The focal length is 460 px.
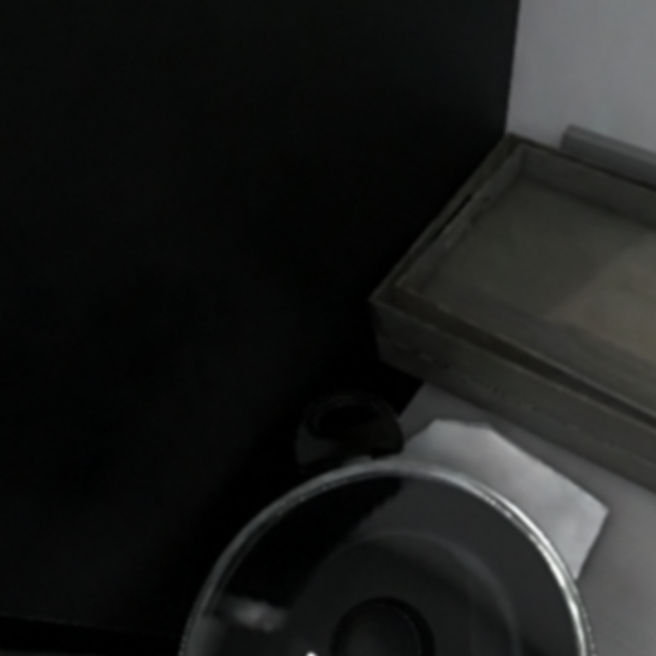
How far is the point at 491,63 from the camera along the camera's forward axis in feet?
1.668

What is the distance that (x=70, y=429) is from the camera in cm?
28.6

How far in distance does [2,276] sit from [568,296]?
1.415 feet

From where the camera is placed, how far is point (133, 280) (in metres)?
0.290

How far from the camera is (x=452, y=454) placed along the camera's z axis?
41.3cm

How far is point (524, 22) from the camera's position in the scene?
53.5 cm

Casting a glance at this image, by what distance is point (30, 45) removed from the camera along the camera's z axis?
0.235 metres

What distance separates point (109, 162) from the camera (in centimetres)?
26.6

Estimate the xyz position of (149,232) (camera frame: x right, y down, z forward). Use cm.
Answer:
(-7.7, -3.6, 28.9)

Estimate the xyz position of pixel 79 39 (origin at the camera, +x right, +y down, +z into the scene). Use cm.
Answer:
(-8.1, -9.7, 24.6)

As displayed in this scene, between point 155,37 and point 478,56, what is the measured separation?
33.0 cm

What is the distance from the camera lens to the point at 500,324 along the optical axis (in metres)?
0.449

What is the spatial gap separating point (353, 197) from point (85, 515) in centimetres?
29.1

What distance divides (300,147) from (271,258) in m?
0.070
